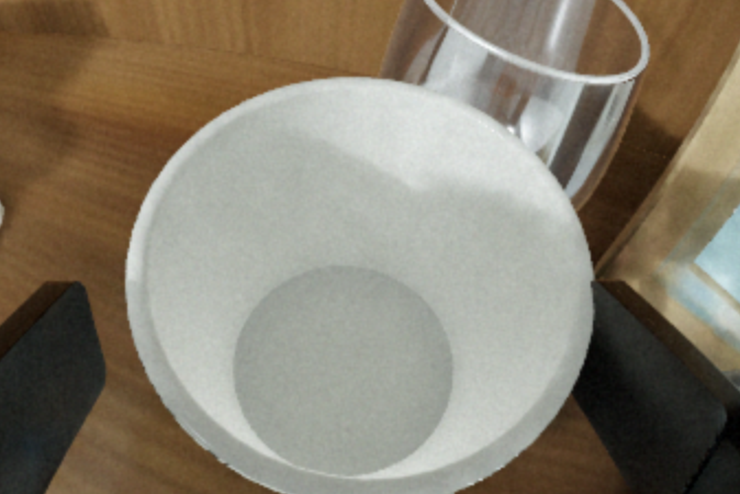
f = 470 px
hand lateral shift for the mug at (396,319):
right 2.2 cm
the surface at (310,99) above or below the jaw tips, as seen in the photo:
above
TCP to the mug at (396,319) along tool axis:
5.8 cm
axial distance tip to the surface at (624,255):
6.1 cm
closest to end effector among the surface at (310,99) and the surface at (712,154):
the surface at (310,99)
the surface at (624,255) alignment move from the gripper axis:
right 11.0 cm, then down 2.0 cm
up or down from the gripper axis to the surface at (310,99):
up
